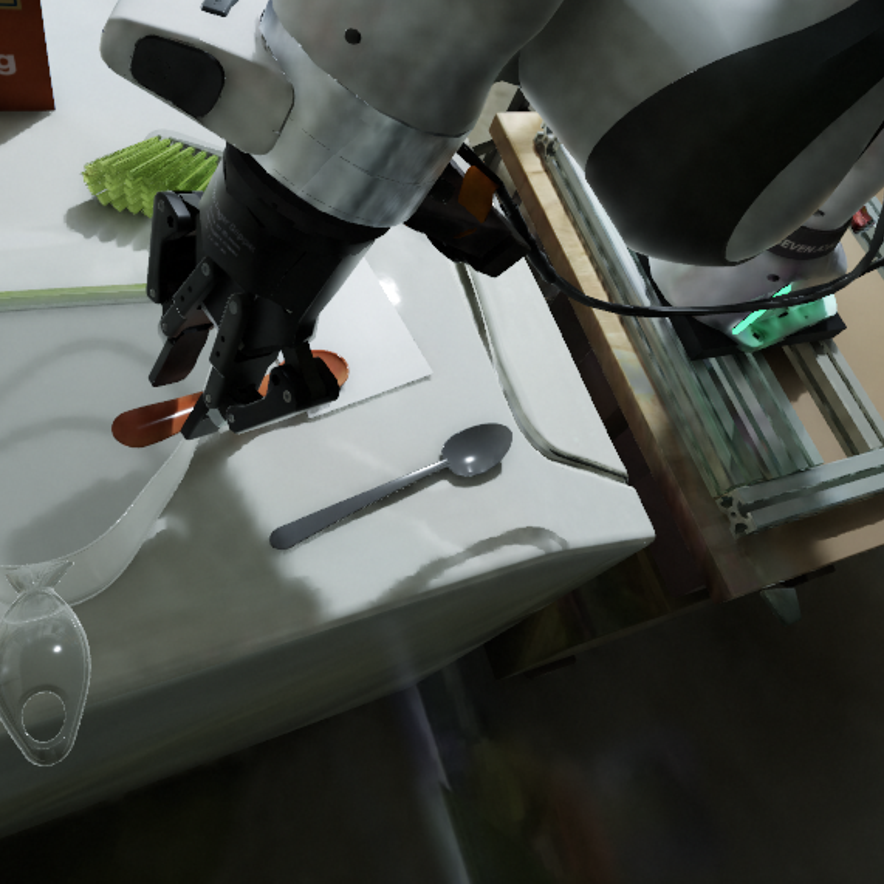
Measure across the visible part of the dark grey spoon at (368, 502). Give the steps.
Actual size ≈ 17.7 cm
Edge pixels: (276, 549), (511, 431)
Apparent size = √((511 − 276)² + (549 − 431)²) = 263 px
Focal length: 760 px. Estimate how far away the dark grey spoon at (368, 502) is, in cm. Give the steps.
Distance from the camera = focal length × actual size / apparent size = 760 × 17.7 / 263 = 51.1 cm
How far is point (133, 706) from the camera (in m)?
0.450
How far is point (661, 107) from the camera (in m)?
0.251
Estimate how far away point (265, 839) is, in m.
1.139
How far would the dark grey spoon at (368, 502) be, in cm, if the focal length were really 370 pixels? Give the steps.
Distance from the camera = focal length × actual size / apparent size = 370 × 17.7 / 263 = 24.9 cm
